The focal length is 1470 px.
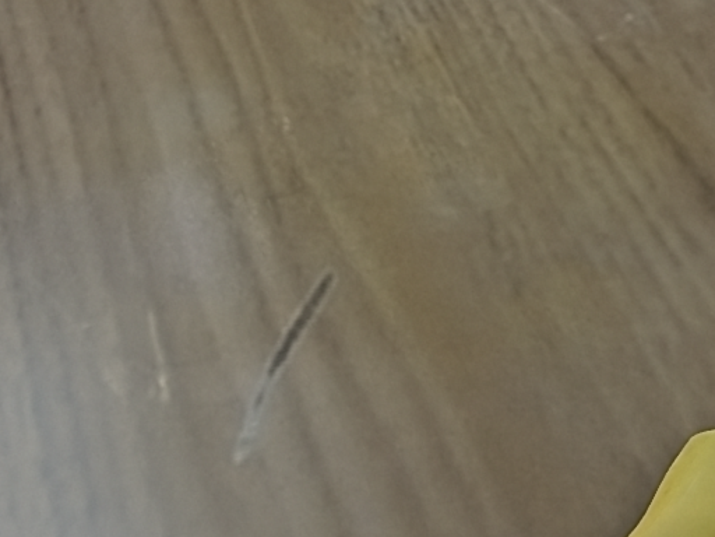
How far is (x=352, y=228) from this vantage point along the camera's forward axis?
254mm

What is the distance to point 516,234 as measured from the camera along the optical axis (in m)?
0.250

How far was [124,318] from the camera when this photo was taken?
0.809ft

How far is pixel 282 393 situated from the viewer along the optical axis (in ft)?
0.765

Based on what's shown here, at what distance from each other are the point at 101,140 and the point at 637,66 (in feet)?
0.333

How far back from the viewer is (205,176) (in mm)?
266

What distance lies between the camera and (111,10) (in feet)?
0.986

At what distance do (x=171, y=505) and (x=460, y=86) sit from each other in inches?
3.89

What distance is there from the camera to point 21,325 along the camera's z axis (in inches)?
9.76

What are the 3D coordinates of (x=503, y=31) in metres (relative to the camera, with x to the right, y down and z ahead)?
(0.029, -0.046, 0.285)

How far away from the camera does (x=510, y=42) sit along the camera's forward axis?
0.926 feet

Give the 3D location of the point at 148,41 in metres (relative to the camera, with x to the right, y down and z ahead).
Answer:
(-0.041, -0.045, 0.293)

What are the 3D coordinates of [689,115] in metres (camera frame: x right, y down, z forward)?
(0.061, -0.028, 0.264)

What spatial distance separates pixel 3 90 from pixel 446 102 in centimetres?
8.6

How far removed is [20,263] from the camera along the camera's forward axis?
257 mm
